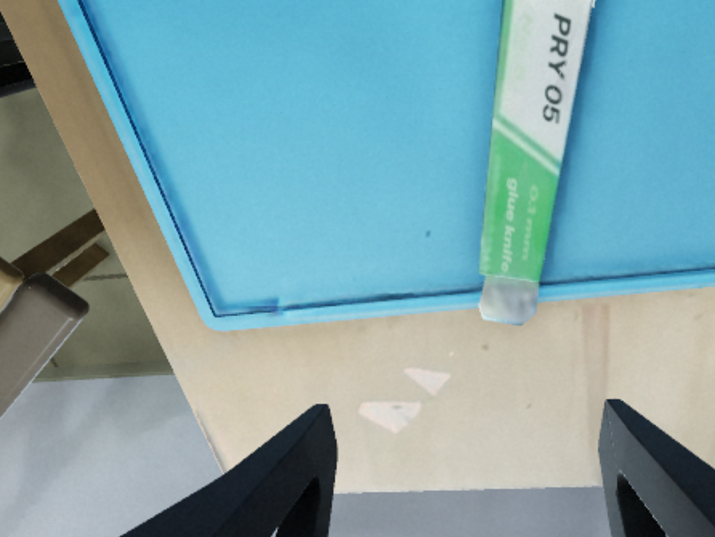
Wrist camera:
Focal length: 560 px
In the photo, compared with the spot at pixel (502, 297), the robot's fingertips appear lower.
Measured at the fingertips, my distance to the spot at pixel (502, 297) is 85 mm.
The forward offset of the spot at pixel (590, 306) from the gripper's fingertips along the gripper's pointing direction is 87 mm.
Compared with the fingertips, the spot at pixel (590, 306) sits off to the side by 45 mm right.
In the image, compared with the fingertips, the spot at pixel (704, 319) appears higher.
